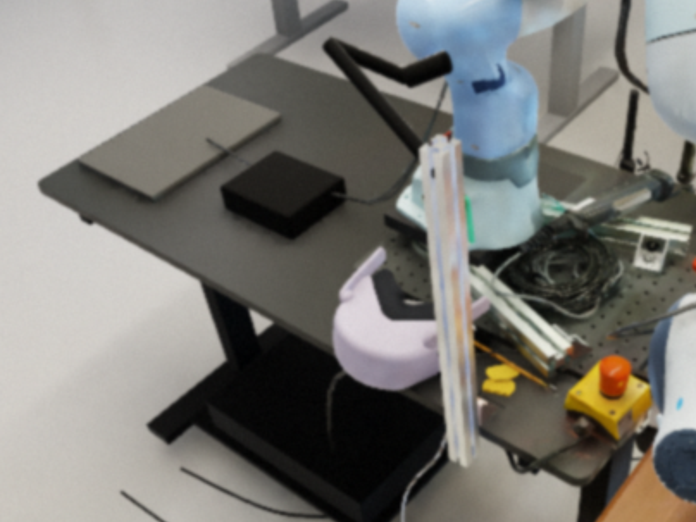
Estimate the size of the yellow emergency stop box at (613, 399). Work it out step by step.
True size ≈ 10.1 cm
Edges: (578, 435), (635, 378)
Apparent size = √((635 - 578)² + (435 - 378)²) = 81 px
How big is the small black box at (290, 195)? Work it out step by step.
True size ≈ 17.5 cm
Edges: (239, 172), (328, 213)
Apparent size = √((328 - 239)² + (213 - 172)²) = 98 px
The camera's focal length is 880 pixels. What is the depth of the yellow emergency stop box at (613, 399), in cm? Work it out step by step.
Distance = focal length × true size / apparent size = 880 × 10.1 / 81 = 109.7 cm
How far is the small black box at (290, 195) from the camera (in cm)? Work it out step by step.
Distance = focal length × true size / apparent size = 880 × 17.5 / 98 = 157.1 cm
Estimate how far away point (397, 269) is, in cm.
135.0
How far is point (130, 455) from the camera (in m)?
2.156
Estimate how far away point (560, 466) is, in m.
1.075
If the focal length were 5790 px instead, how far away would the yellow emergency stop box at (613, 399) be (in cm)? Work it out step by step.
Distance = focal length × true size / apparent size = 5790 × 10.1 / 81 = 722.0 cm
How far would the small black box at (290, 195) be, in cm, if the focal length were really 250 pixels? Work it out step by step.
Distance = focal length × true size / apparent size = 250 × 17.5 / 98 = 44.6 cm
